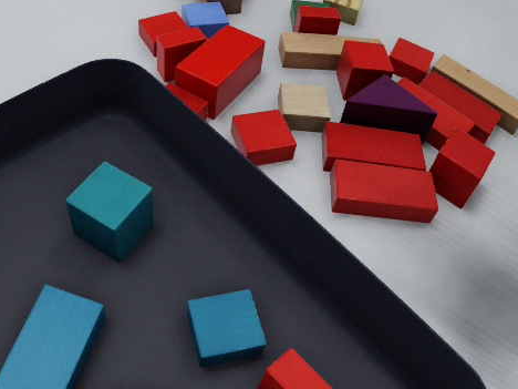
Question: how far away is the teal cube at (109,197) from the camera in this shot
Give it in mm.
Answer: Approx. 245 millimetres.

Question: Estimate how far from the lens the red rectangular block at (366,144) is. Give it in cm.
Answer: Approx. 29.7 centimetres.

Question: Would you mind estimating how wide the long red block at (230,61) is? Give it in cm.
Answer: Approx. 4.1 centimetres.

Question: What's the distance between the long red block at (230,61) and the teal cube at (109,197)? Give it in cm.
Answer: Approx. 12.4 centimetres.

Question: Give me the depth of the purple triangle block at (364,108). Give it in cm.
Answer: Approx. 30.0 centimetres.

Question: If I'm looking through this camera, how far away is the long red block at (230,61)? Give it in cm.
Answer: Approx. 31.6 centimetres.

